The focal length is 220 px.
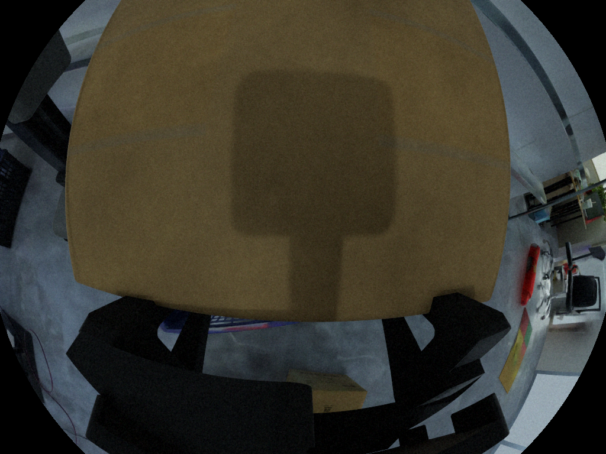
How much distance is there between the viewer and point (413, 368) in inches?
2.65

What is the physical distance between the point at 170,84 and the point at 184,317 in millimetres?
649

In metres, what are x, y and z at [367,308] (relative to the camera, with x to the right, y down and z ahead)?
(0.020, 0.025, 0.061)

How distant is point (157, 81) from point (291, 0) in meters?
0.050

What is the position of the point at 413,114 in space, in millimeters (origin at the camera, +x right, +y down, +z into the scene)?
(33, -33, 52)

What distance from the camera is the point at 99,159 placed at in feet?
0.156

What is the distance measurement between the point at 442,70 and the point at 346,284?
0.080m

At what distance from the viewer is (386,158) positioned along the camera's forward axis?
0.177ft

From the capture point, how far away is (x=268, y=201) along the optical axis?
0.178ft

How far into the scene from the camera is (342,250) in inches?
2.26

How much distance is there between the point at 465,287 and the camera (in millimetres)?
64

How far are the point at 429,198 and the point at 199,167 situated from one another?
0.065 meters

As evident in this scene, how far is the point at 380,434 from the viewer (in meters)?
0.054

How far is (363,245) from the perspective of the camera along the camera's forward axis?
0.058 m

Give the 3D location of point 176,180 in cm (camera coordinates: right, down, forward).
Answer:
(-3.4, -1.3, 5.1)

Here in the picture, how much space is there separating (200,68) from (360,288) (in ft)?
0.262

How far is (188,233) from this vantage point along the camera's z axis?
2.13 inches

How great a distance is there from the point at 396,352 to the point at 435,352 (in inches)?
1.29
